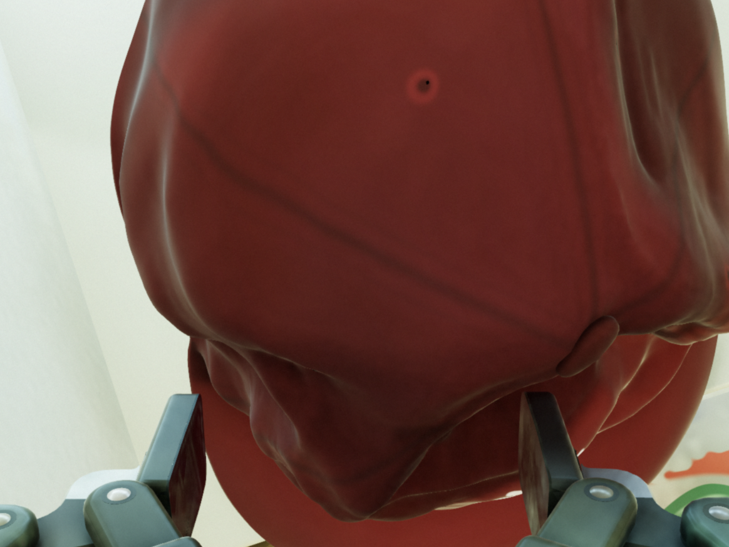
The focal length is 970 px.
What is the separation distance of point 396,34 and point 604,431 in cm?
20.2

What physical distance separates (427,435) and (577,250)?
5.0cm

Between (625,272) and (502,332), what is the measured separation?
0.026m

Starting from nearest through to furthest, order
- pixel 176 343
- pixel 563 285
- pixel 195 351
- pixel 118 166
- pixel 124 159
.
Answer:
1. pixel 563 285
2. pixel 124 159
3. pixel 118 166
4. pixel 195 351
5. pixel 176 343

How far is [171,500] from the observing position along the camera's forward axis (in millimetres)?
175

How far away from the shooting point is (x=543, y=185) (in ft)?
0.539

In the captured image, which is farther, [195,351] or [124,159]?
[195,351]

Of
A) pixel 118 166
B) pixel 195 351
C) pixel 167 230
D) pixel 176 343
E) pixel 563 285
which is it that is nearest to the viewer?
pixel 563 285

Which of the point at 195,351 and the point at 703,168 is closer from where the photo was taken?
the point at 703,168

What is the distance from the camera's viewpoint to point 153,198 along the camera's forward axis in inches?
8.34

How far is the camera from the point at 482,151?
16.6 cm

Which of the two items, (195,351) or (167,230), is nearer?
(167,230)

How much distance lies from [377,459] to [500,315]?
48 mm

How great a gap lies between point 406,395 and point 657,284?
0.165ft

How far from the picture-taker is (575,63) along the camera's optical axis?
0.166 meters

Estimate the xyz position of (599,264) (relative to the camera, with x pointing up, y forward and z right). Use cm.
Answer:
(0.2, 16.8, 4.1)

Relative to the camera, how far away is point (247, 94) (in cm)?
17.9

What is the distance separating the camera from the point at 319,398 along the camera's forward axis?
7.76 inches

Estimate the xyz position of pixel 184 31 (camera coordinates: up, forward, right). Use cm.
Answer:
(4.9, 19.5, -3.6)

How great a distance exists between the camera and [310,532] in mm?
330

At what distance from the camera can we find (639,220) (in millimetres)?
174

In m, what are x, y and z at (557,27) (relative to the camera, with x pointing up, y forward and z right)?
(0.042, 0.166, 0.033)

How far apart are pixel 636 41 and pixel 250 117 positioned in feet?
0.254
